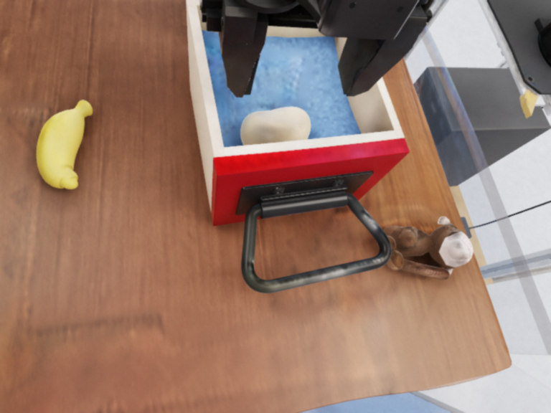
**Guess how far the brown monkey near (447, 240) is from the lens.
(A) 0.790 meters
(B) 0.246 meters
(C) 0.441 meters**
B

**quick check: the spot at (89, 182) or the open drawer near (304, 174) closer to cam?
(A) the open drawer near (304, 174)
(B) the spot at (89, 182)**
A

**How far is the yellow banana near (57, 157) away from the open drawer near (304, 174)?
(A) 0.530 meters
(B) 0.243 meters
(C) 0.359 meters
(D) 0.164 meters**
D

